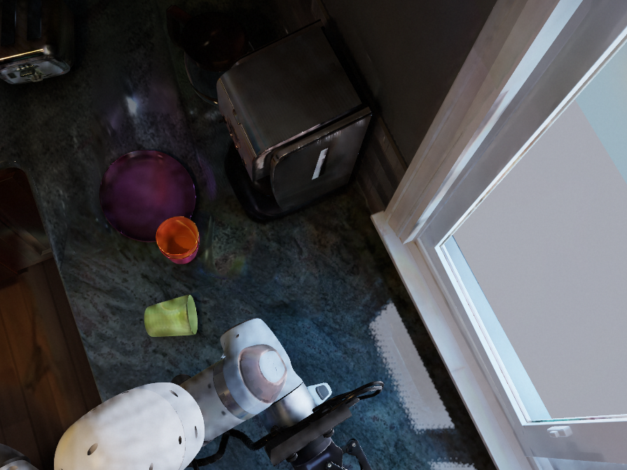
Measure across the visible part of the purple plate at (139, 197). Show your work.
True span ≈ 18.6 cm
Edges: (107, 219), (184, 168)
Span in pixels = √((184 − 107)² + (219 − 168)²) = 92 px
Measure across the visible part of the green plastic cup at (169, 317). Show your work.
True span ≈ 6.6 cm
Edges: (168, 300), (172, 336)
Span in pixels = √((172 − 168)² + (336 − 300)²) = 36 px
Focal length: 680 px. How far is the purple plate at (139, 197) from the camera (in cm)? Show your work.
Depth = focal length × true span ÷ span in pixels = 680 × 18.6 ÷ 92 = 137.5 cm
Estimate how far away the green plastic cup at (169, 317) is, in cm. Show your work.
Depth = focal length × true span ÷ span in pixels = 680 × 6.6 ÷ 36 = 124.7 cm
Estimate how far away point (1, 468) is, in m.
0.66
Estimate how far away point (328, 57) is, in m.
1.13
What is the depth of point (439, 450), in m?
1.29
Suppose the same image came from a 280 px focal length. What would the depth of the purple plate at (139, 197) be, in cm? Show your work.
Depth = focal length × true span ÷ span in pixels = 280 × 18.6 ÷ 92 = 56.6 cm
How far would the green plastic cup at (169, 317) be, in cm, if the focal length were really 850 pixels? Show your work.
Depth = focal length × true span ÷ span in pixels = 850 × 6.6 ÷ 36 = 155.8 cm
